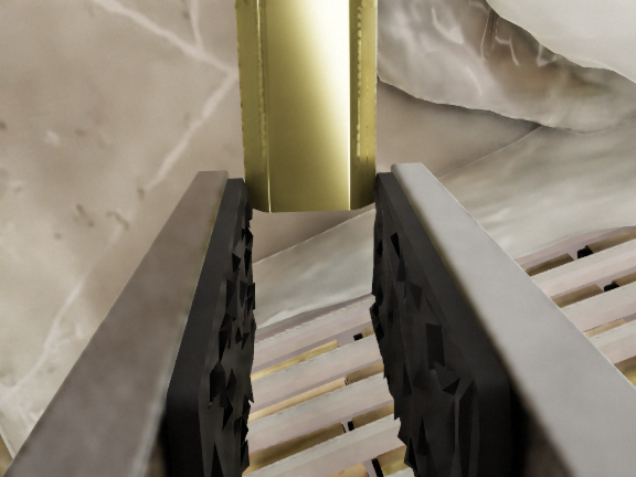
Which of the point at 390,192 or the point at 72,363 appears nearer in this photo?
the point at 390,192

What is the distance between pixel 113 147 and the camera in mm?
262

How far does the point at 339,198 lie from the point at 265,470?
119 mm

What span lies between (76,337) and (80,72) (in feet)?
0.349

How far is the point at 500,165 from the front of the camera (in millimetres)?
264

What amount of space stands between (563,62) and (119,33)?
15.0 cm

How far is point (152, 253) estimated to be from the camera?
64 mm

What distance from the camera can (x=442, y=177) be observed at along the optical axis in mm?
271

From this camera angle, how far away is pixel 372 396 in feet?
0.668

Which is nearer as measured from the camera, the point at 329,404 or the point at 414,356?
the point at 414,356

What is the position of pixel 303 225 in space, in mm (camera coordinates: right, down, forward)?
(-6, -5, 276)

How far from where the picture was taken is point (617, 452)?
0.120ft

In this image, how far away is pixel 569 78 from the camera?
0.242 m

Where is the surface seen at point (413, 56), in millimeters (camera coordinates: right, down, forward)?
(32, -61, 241)

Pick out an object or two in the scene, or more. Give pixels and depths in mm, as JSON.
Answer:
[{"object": "gold metal tube", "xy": [330, 85], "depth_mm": 83}]

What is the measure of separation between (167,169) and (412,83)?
9.4 centimetres

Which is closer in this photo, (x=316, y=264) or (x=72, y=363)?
(x=316, y=264)

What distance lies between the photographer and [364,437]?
7.30 inches
